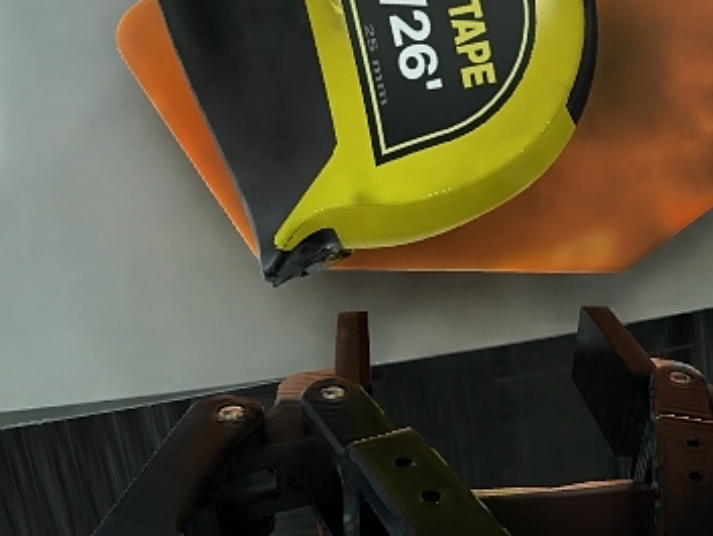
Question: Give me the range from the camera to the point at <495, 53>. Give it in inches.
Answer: 4.1 inches

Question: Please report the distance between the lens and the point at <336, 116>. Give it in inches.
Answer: 4.2 inches

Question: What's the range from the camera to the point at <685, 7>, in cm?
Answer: 15.3 centimeters

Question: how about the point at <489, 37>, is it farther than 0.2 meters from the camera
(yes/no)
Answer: No

